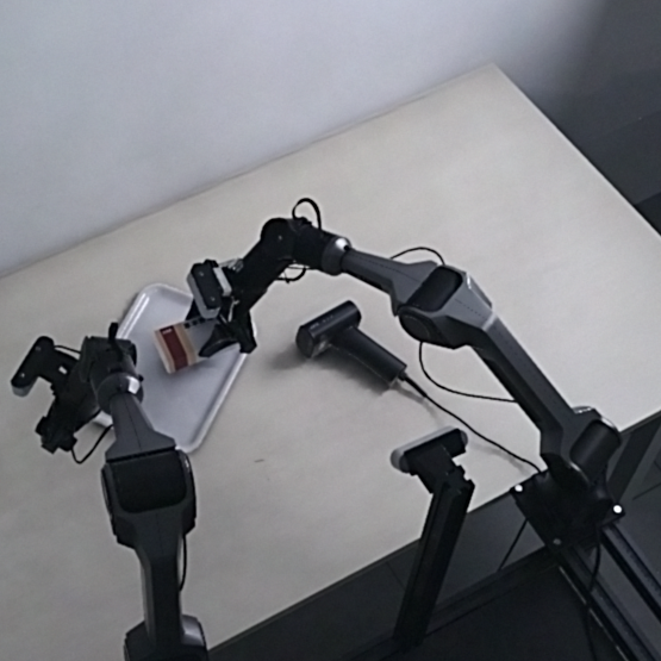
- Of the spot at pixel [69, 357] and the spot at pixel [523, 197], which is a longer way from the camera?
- The spot at pixel [523, 197].
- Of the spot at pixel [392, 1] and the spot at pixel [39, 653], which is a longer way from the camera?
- The spot at pixel [392, 1].
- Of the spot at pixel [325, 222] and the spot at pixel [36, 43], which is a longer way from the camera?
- The spot at pixel [325, 222].
